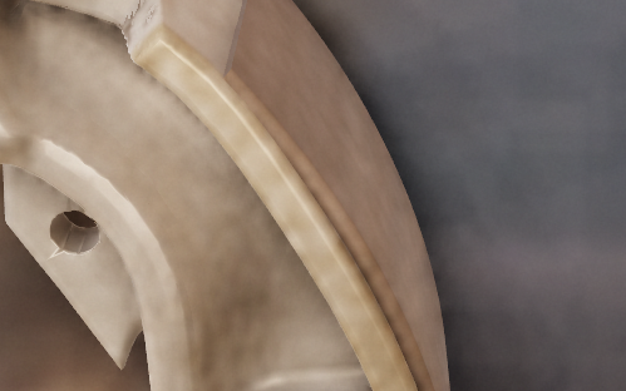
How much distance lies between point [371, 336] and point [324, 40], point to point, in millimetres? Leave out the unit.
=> 29
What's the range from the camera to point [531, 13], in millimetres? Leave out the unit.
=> 92
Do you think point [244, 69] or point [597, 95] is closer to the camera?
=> point [244, 69]
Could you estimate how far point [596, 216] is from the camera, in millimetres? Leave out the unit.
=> 101
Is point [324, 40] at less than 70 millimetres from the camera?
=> no
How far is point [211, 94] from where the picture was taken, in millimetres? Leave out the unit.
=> 68
